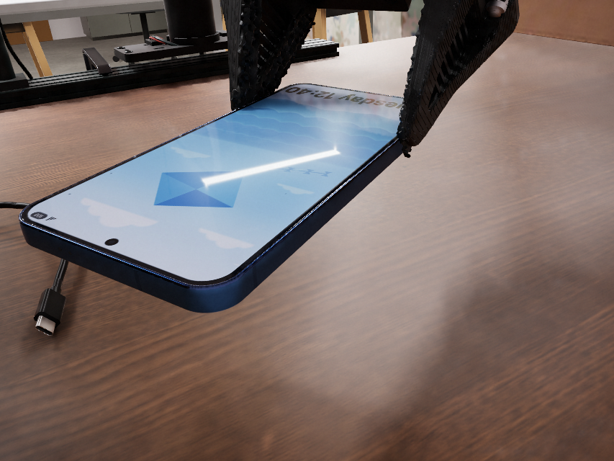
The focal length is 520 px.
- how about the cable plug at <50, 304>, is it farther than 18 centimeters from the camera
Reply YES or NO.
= YES
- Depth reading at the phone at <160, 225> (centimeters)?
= 14.2
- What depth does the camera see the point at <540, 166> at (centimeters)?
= 39.2
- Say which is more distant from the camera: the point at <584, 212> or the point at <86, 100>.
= point at <86, 100>
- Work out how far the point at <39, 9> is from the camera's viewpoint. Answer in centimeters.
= 128.0
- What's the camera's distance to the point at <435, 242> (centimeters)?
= 30.2
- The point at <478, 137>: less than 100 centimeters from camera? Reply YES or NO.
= YES
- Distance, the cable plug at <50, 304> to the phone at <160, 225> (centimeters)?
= 14.0
